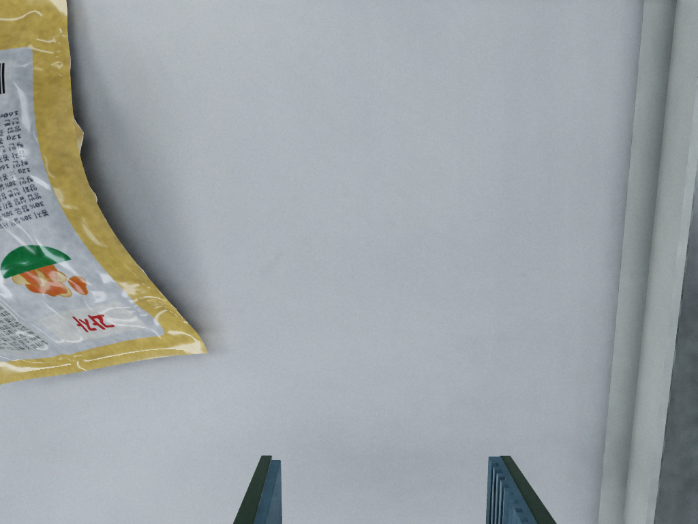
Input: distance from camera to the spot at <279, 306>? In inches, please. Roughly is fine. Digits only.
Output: 13
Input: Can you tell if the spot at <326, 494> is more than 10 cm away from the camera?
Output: yes
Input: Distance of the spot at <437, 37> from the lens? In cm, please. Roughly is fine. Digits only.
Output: 27
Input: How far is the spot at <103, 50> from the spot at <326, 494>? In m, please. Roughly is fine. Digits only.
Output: 0.31
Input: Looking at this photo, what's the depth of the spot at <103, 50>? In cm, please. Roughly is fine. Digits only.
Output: 32
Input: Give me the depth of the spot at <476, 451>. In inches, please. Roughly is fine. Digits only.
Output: 13
